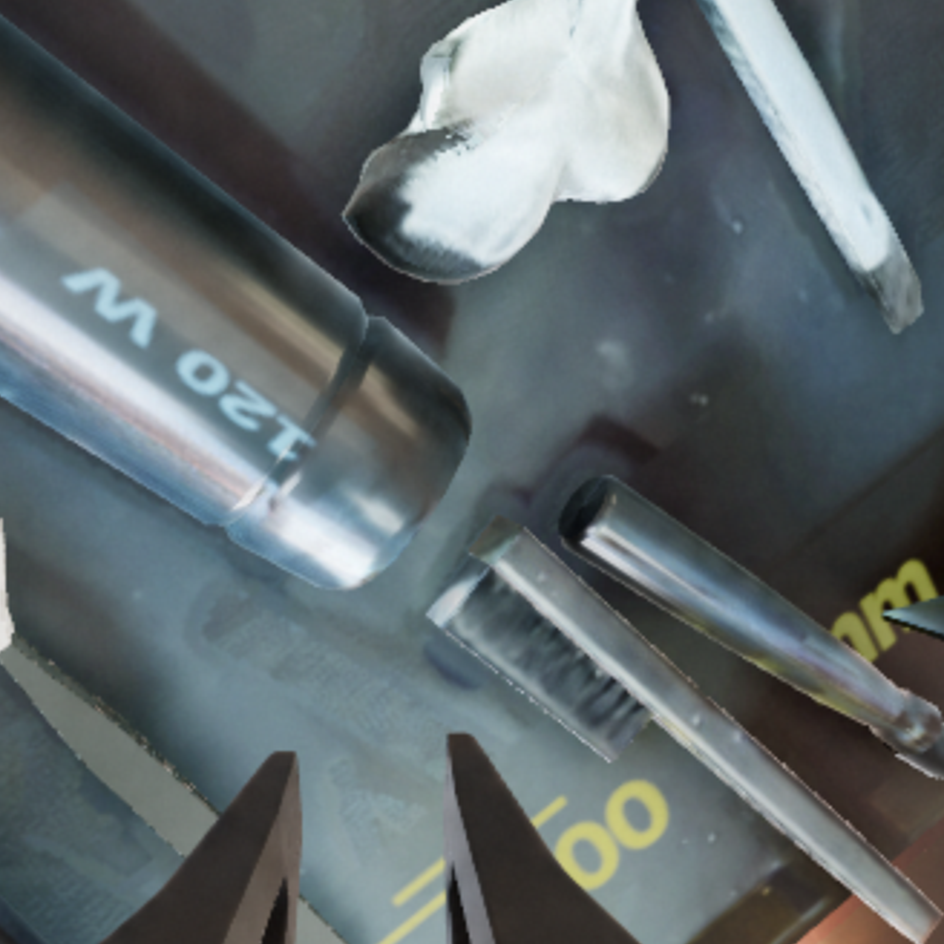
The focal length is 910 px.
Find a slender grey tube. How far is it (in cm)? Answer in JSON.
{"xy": [608, 533], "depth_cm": 17.2}
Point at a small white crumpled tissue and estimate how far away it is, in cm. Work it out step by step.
Pixel: (542, 90)
Edges: (452, 33), (650, 181)
Size in pixels = √((650 − 452)² + (181 − 33)²) = 247 px
Physical size ≈ 4.1 cm
Distance from the camera = focal length × physical size / size in pixels = 910 × 4.1 / 247 = 15.1 cm
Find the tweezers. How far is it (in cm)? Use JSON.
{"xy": [145, 764], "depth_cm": 16.7}
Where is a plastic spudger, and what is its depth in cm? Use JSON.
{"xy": [743, 15], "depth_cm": 16.9}
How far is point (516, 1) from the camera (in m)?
0.14
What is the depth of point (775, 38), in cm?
17.2
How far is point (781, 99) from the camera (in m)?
0.17
